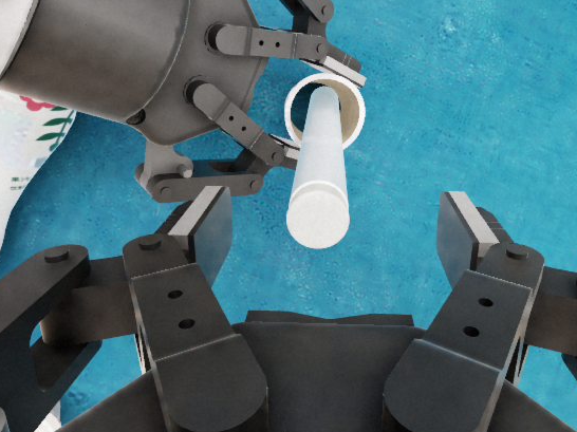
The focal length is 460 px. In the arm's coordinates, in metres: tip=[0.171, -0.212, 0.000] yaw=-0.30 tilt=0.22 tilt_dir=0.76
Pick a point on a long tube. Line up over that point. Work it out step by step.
Long tube: at (323, 111)
Where the gripper would land: (327, 198)
Error right in the image ≈ 0.005 m
Error up in the image ≈ 0.033 m
Image right, in the arm's axes = (cos(yaw), sin(yaw)) = (cos(-0.30), sin(-0.30)) = (0.955, -0.296)
Image up, in the arm's axes = (-sin(yaw), cos(yaw)) = (0.296, 0.955)
Move = error right × image right + error up × image up = 0.005 × (0.955, -0.296) + 0.033 × (0.296, 0.955) = (0.015, 0.030) m
New position = tip + move = (0.171, -0.212) + (0.015, 0.030) = (0.186, -0.182) m
Length of the move = √(0.015² + 0.030²) = 0.034 m
Lined up already (within 0.02 m)? 0.034 ≥ 0.02, so no
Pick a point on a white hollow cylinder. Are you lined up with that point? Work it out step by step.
White hollow cylinder: at (349, 102)
Where the gripper would land: (327, 198)
Error right in the image ≈ 0.024 m
Error up in the image ≈ 0.038 m
Image right, in the arm's axes = (cos(yaw), sin(yaw)) = (cos(-0.30), sin(-0.30)) = (0.955, -0.296)
Image up, in the arm's axes = (-sin(yaw), cos(yaw)) = (0.296, 0.955)
Move = error right × image right + error up × image up = 0.024 × (0.955, -0.296) + 0.038 × (0.296, 0.955) = (0.034, 0.029) m
New position = tip + move = (0.171, -0.212) + (0.034, 0.029) = (0.205, -0.183) m
Length of the move = √(0.034² + 0.029²) = 0.045 m
Lined up (within 0.02 m)? 0.045 ≥ 0.02, so no
